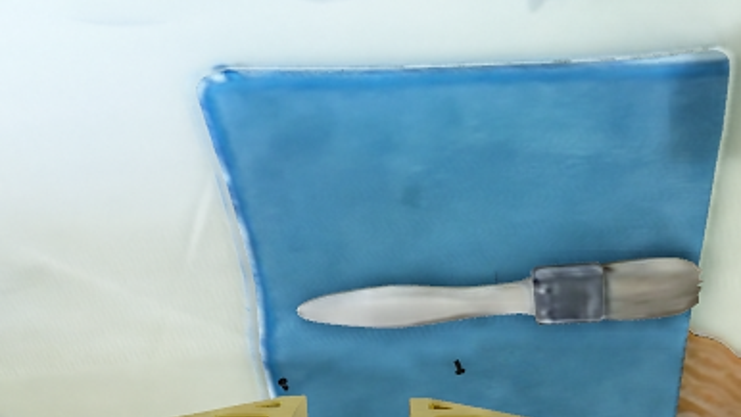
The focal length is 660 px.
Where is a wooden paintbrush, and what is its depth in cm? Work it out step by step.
Pixel: (645, 277)
Edges: (297, 312), (698, 284)
Size in the image = sqrt((698 - 297)^2 + (312 - 284)^2) = 402 px
True size ≈ 16.1 cm
Depth = focal length * true size / size in the image = 660 * 16.1 / 402 = 26.4 cm
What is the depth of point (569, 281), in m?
0.261
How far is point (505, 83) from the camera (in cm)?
24.1
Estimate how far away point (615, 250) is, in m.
0.264
